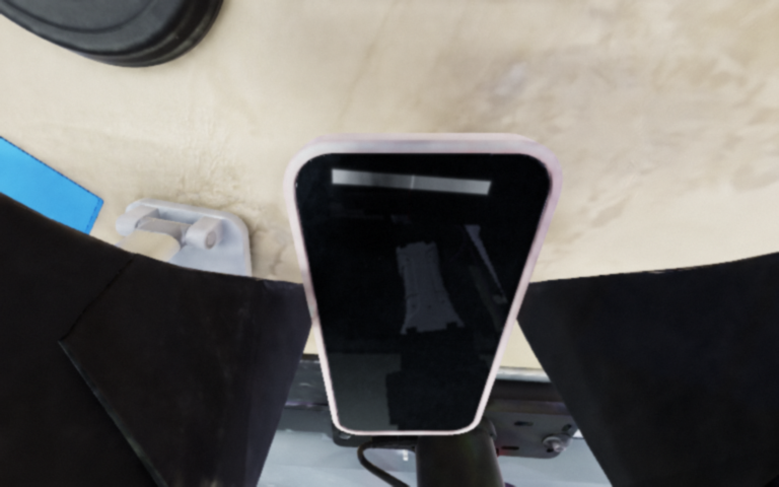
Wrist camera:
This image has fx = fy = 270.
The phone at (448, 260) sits 3.4 inches from the camera.
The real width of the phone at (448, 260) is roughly 2.9 inches.
